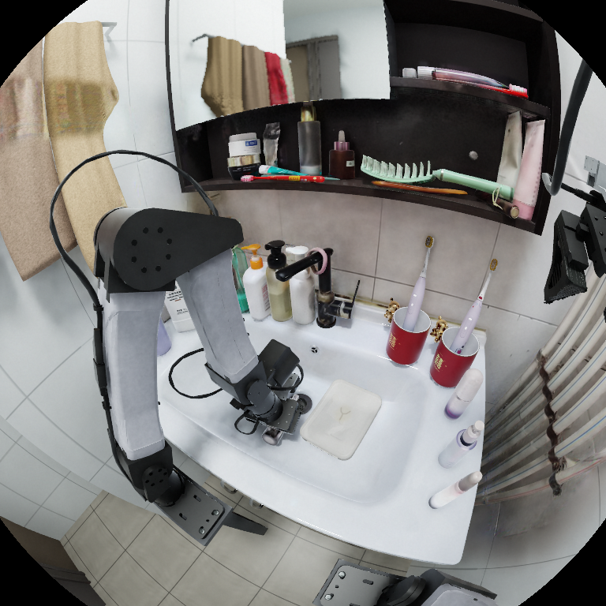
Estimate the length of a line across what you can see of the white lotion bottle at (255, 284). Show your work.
Real size ≈ 19.6 cm
Edges: (253, 244), (258, 320)
Apparent size = sqrt((258 - 253)^2 + (320 - 244)^2) = 76 px
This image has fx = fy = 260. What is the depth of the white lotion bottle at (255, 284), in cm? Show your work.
Depth = focal length * real size / apparent size = 260 * 19.6 / 76 = 67.1 cm
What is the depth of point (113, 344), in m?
0.176
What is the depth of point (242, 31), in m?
0.266
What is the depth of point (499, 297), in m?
0.456
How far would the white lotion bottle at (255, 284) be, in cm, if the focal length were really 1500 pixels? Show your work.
Depth = focal length * real size / apparent size = 1500 * 19.6 / 76 = 386.8 cm
